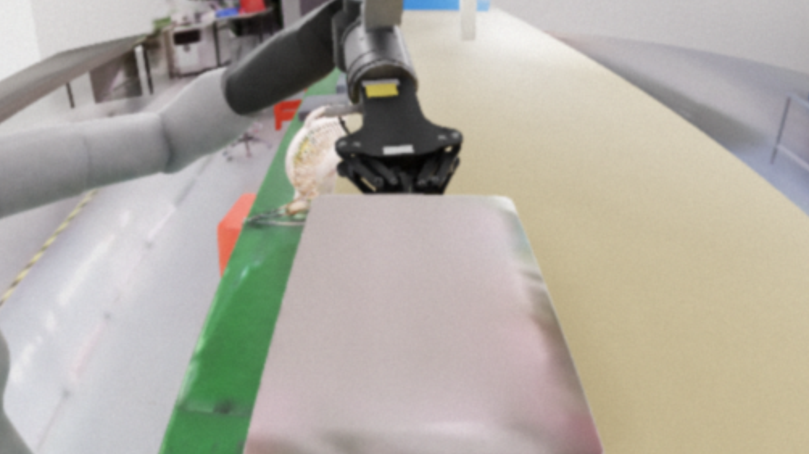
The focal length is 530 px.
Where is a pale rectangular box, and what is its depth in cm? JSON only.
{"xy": [395, 367], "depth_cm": 19.5}
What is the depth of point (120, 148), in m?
0.535
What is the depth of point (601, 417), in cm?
24.9
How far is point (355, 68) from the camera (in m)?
0.398
